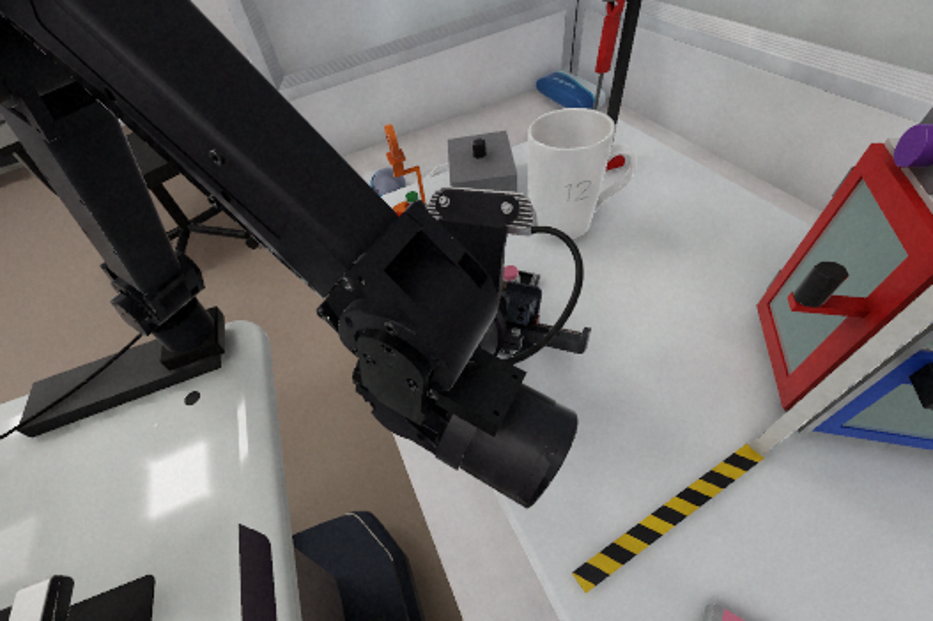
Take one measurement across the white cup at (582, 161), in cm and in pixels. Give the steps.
Physical size ≈ 13.6 cm
Endpoints: (582, 108), (582, 235)
Apparent size = 235 - 108 = 127 px
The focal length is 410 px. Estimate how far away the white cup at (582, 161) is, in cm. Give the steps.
Distance from the camera = focal length × physical size / apparent size = 410 × 13.6 / 127 = 43.9 cm
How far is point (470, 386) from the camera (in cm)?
21.1
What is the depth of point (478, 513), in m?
0.375
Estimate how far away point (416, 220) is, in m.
0.173
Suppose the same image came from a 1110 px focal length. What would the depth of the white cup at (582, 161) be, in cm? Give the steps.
Distance from the camera = focal length × physical size / apparent size = 1110 × 13.6 / 127 = 118.9 cm
